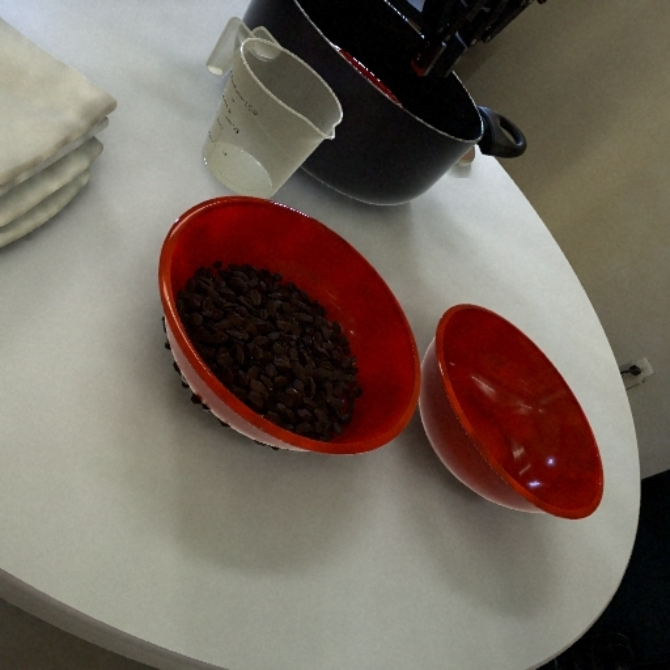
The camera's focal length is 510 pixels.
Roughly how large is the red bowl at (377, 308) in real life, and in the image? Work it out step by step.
Physical size ≈ 15.4 cm
Edges: (175, 222), (392, 439)
Size in the image = √((392 - 175)² + (439 - 222)²) = 307 px
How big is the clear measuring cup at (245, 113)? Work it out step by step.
Physical size ≈ 10.4 cm
Edges: (202, 157), (300, 59)
Size in the image = √((300 - 202)² + (157 - 59)²) = 139 px
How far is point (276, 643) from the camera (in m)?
0.226
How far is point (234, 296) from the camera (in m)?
0.304
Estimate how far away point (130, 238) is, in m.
0.302
